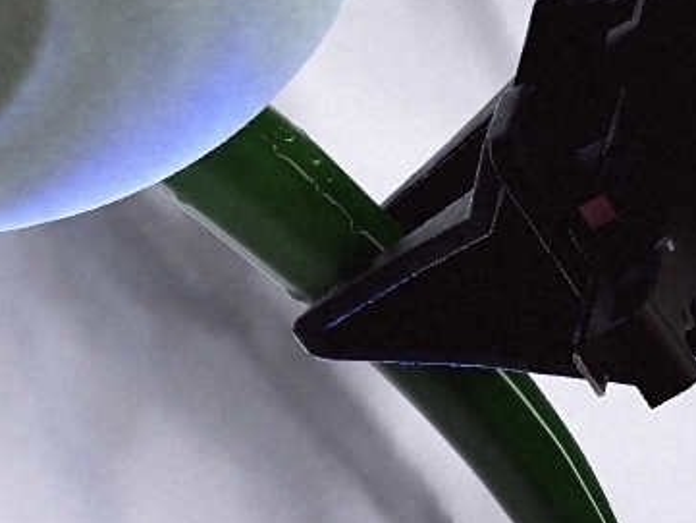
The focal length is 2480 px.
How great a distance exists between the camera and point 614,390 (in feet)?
2.093

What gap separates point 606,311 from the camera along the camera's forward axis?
0.431 m

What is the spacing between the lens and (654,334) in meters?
0.424

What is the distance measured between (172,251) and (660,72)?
124 millimetres

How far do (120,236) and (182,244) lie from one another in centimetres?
1.9

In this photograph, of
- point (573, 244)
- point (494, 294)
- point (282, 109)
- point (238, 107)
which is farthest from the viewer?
point (282, 109)

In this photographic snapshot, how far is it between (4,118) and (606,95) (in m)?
0.181

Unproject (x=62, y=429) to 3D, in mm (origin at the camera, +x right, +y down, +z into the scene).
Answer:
(-55, 32, 473)

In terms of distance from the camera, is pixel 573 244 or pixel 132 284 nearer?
pixel 573 244

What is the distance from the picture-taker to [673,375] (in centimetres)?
42.7

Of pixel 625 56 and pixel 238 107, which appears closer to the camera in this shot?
pixel 238 107

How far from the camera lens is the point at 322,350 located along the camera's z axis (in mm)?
523

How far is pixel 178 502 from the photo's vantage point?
1.589 ft

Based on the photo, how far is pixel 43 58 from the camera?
32.9 centimetres

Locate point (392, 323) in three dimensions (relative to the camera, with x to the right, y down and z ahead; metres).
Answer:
(0.009, 0.013, 0.515)

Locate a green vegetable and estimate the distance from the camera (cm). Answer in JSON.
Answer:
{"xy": [544, 462], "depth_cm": 52.2}

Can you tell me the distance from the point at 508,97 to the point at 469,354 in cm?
5.8

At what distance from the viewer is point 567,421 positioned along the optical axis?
2.007 ft
